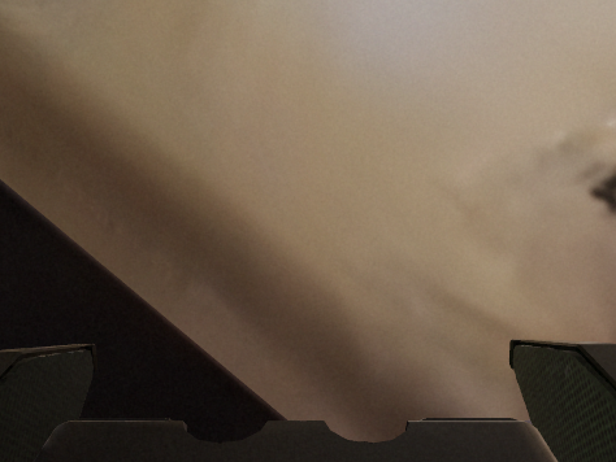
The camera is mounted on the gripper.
Input: Can you tell if the spot at pixel (x=11, y=194) is closer to the camera than the spot at pixel (x=599, y=427)? True or false?
Output: False
Input: Can you tell if the spot at pixel (x=17, y=339) is closer to the camera than the spot at pixel (x=47, y=449)? True or false?
Output: False
Input: Can you tell if the spot at pixel (x=9, y=238) is closer to the camera than the spot at pixel (x=601, y=352)? True or false?
Output: False
Input: How far is the spot at pixel (x=215, y=408) from where the picture was taken?
Output: Approximately 46.9 cm
Input: How far would I have to move to get from the spot at pixel (x=47, y=449) to the spot at pixel (x=11, y=194) in a straight line?
Output: Approximately 47.5 cm
